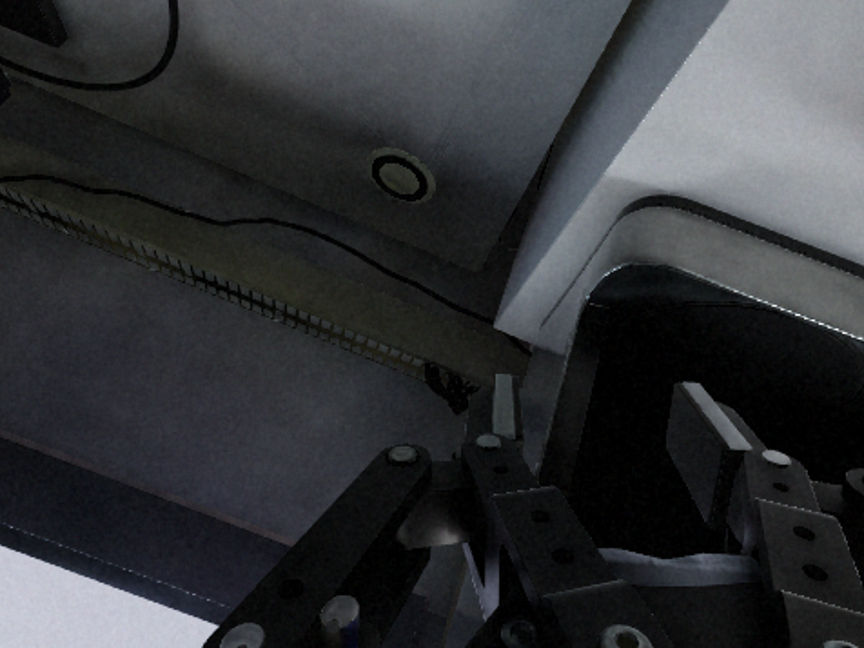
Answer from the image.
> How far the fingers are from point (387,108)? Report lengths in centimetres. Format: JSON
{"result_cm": 39.9}
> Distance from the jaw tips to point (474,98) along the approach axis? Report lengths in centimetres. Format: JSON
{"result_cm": 33.0}
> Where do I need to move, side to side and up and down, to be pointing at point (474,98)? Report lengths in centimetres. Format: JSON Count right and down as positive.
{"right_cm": -5.3, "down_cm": -10.4}
